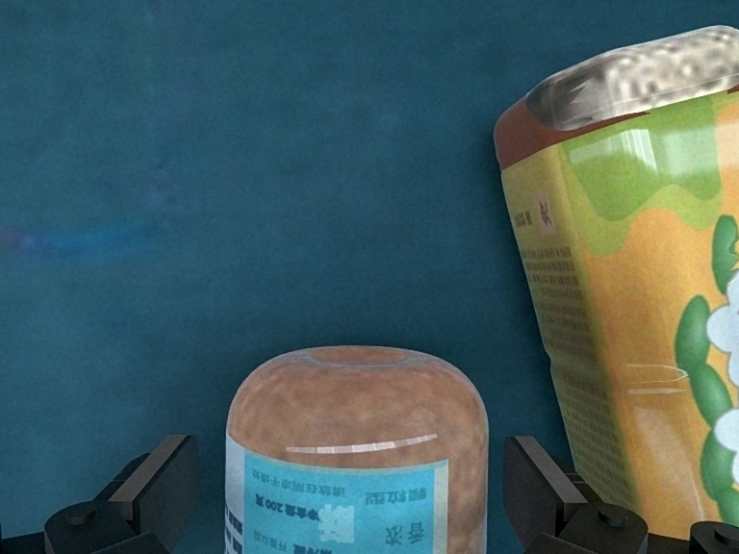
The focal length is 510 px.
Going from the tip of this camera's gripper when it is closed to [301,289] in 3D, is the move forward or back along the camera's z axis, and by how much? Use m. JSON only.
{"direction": "forward", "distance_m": 0.023}

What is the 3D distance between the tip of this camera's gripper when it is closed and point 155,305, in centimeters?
8.0

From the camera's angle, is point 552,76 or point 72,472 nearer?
point 552,76

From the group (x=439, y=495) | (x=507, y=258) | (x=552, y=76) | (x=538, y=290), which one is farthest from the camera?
(x=507, y=258)

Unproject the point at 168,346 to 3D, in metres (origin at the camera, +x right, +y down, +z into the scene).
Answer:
(-0.066, 0.023, 0.167)

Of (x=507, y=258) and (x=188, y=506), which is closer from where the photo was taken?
(x=188, y=506)

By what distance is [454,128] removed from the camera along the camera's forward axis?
175mm

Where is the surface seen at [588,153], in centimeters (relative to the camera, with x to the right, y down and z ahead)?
(5.3, -3.0, 12.3)

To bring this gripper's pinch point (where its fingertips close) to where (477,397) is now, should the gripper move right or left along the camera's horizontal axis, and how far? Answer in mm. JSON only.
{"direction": "right", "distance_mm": 32}

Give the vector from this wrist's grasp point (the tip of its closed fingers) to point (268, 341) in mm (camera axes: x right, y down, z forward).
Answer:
(-29, -31, 22)

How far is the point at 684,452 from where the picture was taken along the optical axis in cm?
12.3

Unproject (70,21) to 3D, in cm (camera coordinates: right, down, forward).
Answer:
(-9.6, -8.2, 16.1)

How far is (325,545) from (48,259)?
0.126 meters

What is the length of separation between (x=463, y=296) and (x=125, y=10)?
0.146 meters

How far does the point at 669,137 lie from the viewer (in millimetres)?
117

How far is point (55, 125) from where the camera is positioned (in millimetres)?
161

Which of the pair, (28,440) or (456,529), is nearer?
(456,529)

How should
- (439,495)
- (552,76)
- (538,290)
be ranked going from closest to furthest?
(439,495)
(552,76)
(538,290)

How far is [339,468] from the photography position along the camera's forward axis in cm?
10.3

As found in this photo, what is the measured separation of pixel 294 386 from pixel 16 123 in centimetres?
12.9

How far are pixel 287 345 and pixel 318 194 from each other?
5.2cm

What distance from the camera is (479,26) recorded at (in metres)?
0.175

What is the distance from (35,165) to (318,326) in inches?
4.11

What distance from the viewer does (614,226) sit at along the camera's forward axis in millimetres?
122

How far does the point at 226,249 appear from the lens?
0.168 meters

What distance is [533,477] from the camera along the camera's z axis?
0.118 m

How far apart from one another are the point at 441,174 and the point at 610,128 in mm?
64
